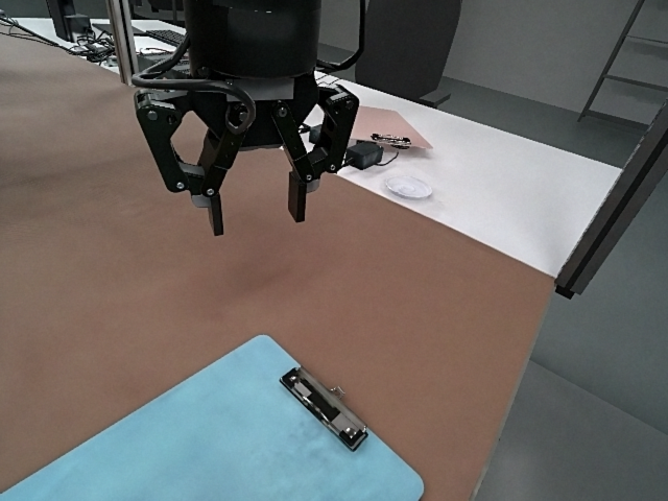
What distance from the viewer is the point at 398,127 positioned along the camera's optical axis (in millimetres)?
1049

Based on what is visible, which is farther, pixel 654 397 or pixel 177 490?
pixel 654 397

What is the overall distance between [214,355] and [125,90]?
3.231ft

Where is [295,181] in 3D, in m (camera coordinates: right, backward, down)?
(-0.030, -0.297, -0.054)

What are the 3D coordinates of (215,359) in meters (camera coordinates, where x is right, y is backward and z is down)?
(-0.126, -0.407, 0.116)

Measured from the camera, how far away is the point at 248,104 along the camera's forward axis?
0.160 metres

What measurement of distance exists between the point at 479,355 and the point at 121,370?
1.296 feet

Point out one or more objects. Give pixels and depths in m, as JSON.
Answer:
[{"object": "black power adapter", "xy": [362, 157], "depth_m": 0.840}, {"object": "white round lid", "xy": [400, 187], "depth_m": 0.809}, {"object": "pink clipboard", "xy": [396, 133], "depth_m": 1.005}]

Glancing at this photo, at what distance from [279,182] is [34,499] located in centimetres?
57.9

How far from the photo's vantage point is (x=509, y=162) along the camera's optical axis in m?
1.038

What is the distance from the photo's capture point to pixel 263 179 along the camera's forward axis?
756 millimetres

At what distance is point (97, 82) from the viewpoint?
3.595ft

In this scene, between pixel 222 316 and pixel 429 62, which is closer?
pixel 222 316

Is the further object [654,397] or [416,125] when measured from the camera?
[654,397]

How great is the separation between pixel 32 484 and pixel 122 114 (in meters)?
0.863

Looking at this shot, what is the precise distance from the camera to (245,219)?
2.068 feet

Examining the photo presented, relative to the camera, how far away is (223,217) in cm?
62.7

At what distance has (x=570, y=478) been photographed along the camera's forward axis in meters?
1.102
